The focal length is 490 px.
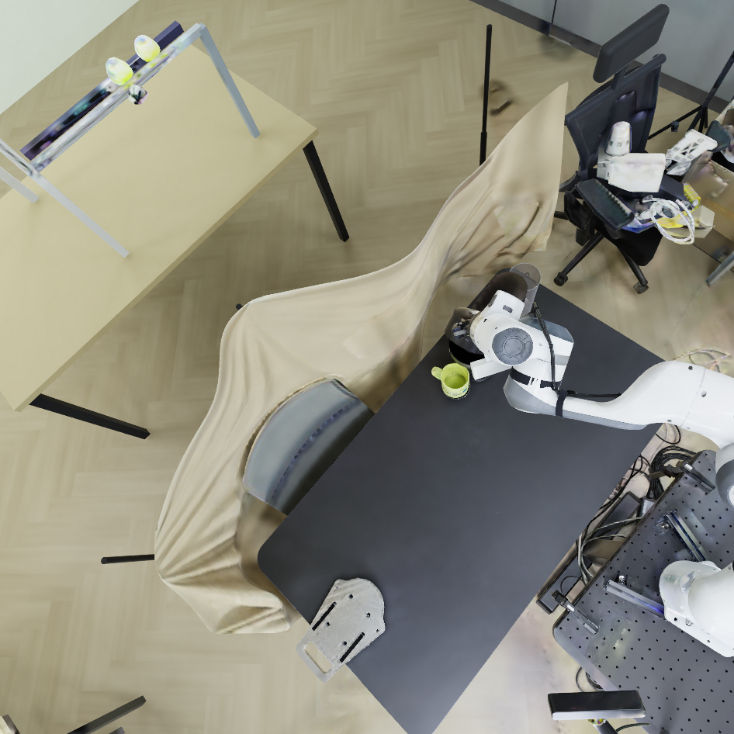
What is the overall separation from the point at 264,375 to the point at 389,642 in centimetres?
83.6

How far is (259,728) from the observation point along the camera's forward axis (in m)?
2.039

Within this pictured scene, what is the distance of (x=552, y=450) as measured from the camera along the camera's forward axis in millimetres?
1474

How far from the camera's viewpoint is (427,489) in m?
1.506

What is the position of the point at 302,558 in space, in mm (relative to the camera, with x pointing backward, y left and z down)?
(-1509, 198, 586)

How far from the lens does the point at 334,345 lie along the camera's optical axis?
148.5 cm

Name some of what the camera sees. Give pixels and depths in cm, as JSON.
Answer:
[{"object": "metal plate", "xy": [348, 614], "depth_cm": 141.7}, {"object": "yellow green mug", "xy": [453, 379], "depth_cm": 155.4}]

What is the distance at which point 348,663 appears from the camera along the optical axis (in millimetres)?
1394

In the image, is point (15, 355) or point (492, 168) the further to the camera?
point (15, 355)

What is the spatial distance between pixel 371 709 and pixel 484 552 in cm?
106.3

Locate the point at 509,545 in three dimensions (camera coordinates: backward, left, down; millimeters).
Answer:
(-1413, -411, 516)

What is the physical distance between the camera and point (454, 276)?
2.509 metres

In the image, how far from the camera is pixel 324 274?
268.4cm

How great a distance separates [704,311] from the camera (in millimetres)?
2241

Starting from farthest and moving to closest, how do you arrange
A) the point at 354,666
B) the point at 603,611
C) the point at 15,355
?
the point at 15,355 > the point at 354,666 > the point at 603,611

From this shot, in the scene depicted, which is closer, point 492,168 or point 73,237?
point 492,168

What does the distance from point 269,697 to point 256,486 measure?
1102 millimetres

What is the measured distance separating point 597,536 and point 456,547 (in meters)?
0.893
